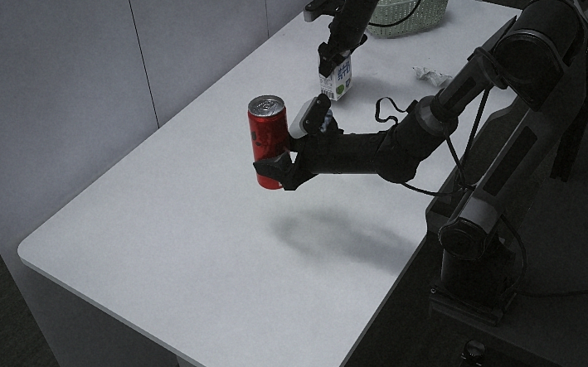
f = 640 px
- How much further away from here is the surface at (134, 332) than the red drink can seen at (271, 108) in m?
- 0.59m
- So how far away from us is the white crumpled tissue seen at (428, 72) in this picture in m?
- 1.38m
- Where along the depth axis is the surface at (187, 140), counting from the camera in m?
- 1.29m
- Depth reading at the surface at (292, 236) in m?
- 1.09m
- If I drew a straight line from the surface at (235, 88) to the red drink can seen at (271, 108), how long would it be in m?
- 0.51m
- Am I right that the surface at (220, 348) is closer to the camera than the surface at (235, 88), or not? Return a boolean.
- true
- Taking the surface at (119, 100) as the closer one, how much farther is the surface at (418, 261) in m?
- 0.79m
